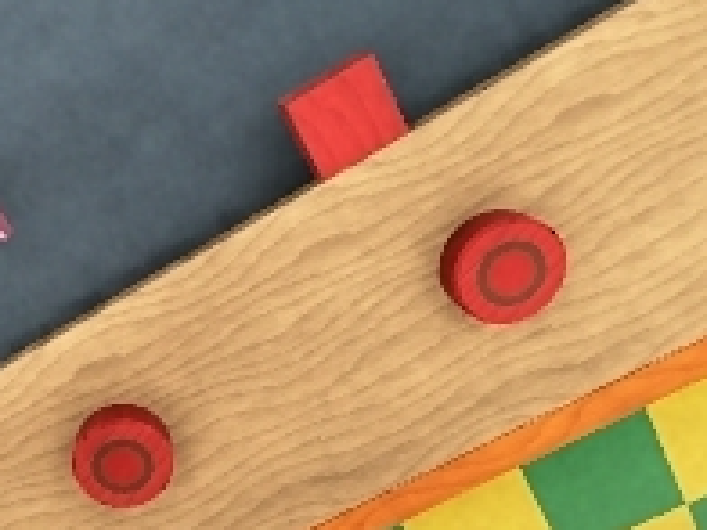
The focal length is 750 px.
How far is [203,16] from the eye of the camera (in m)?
0.21

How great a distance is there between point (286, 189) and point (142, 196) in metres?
0.04

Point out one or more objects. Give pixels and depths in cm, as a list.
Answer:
- draughtsman (124, 477): 17.9 cm

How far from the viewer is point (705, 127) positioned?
207 mm

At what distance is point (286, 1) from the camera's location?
0.692 ft

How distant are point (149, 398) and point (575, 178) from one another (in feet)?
0.38

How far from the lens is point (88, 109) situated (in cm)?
20.2

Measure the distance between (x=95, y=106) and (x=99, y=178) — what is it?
0.02m

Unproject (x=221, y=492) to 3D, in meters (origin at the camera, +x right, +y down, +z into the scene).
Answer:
(-0.038, 0.063, 0.200)

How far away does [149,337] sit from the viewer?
0.18 meters

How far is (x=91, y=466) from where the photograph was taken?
176 mm

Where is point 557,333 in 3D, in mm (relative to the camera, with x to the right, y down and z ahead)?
(46, 19, 213)

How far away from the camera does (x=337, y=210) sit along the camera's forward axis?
0.614 ft

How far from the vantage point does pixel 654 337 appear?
220 millimetres
